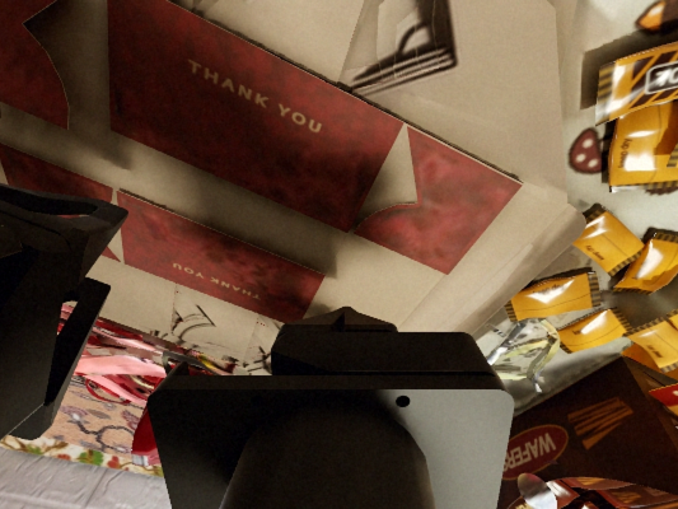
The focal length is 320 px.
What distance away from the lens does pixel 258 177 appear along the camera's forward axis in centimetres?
18.1

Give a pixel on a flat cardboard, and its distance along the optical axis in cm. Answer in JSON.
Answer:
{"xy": [482, 54], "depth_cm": 12.9}

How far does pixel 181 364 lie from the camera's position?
4.02 inches

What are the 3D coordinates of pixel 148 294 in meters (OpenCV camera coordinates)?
(-0.155, 0.033, 0.277)

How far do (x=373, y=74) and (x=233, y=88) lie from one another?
66 millimetres

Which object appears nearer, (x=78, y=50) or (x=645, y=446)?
(x=78, y=50)

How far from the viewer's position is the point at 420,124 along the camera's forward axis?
0.156 meters

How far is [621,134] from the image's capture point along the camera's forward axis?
14.1 centimetres

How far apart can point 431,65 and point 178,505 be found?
0.188m

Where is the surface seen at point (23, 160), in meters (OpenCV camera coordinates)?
(-0.186, -0.056, 0.206)

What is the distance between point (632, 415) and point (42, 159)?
1.380 feet

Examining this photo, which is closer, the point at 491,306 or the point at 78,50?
the point at 78,50

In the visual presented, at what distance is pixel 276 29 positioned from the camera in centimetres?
14.4

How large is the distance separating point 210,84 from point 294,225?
84mm

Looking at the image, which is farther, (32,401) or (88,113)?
(88,113)

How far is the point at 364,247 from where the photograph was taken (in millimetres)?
204

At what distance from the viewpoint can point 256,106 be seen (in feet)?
0.524

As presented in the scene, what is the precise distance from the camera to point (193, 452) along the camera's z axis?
0.098m

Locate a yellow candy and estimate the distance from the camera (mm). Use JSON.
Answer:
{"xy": [620, 90], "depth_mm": 128}
